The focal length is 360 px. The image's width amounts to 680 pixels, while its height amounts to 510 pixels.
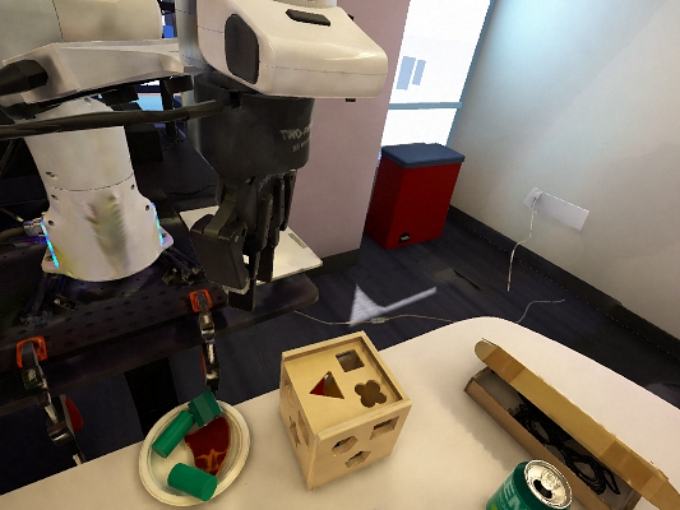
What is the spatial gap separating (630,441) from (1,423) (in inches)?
70.84

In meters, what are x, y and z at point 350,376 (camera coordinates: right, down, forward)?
(0.014, 0.177, 0.518)

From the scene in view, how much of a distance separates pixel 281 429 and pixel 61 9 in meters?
0.606

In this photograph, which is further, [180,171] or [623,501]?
[180,171]

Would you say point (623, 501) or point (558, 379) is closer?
point (623, 501)

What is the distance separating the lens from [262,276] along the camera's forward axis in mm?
329

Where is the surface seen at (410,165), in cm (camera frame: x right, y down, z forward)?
(41.4, -53.5, 213.3)

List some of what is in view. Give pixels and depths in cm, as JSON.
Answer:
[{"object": "toy steak", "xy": [212, 457], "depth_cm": 50.8}, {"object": "green cylinder", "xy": [179, 429], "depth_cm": 51.9}, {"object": "plate", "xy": [153, 477], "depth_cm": 47.7}, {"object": "black cable", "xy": [524, 418], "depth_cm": 60.9}, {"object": "red bin", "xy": [399, 174], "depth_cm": 219.1}, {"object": "wooden shape sorter cube", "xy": [384, 415], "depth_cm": 46.5}]

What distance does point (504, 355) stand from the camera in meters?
0.615

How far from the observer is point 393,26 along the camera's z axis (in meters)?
1.512

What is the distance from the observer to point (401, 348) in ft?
2.455

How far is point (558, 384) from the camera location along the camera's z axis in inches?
28.72

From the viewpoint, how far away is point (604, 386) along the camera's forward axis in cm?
74.1

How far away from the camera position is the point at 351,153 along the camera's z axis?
1757 mm

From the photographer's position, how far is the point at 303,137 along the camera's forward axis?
224mm

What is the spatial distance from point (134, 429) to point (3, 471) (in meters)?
0.371

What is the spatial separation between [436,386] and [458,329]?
181 millimetres

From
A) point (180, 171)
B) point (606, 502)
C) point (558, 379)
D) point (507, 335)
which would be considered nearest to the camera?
point (606, 502)
